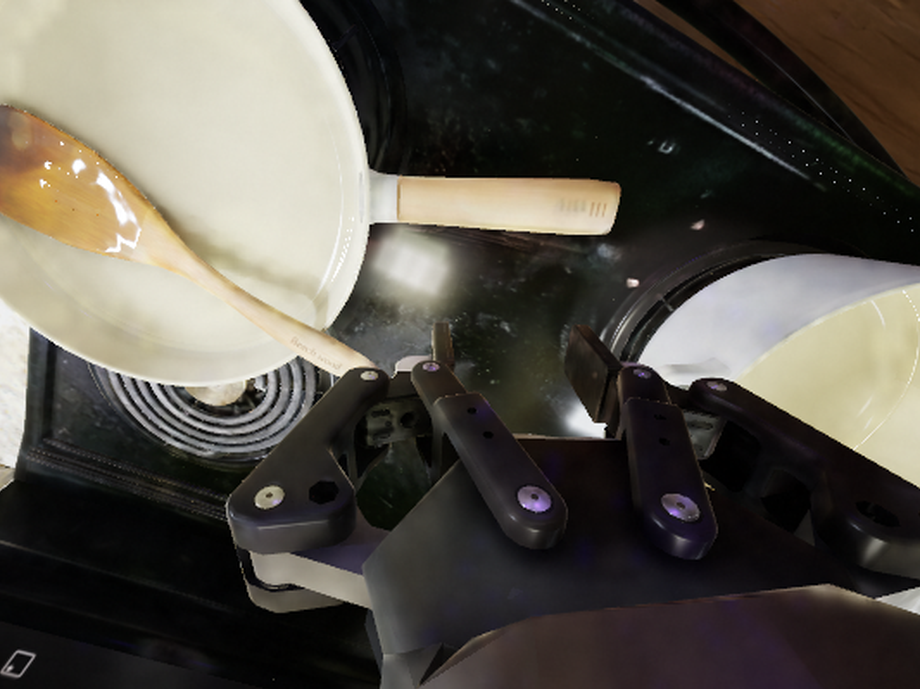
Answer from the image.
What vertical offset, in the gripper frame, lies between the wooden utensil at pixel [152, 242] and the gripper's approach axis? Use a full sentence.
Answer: In the wrist view, the vertical jog that puts the tool tip in line with the wooden utensil is 0.013m up.
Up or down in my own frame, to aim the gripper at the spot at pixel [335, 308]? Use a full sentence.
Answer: In the gripper frame, pointing straight at the spot at pixel [335, 308] requires the gripper to move down.
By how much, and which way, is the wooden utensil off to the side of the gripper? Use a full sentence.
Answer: With respect to the gripper tips, the lateral displacement of the wooden utensil is 0.234m left.
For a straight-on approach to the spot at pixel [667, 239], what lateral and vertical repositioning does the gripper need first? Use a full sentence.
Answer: To aim the arm at the spot at pixel [667, 239], jog it 0.154m right and 0.009m up.
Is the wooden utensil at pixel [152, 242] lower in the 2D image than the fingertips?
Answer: No.
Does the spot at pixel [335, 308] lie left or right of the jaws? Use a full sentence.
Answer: The side of the gripper that the spot at pixel [335, 308] is on is the left.
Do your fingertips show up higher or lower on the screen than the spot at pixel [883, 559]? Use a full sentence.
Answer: The fingertips are higher in the picture.
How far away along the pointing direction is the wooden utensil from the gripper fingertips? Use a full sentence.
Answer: Depth-wise, along the approach, the wooden utensil lies in front of the fingers by 0.131m.
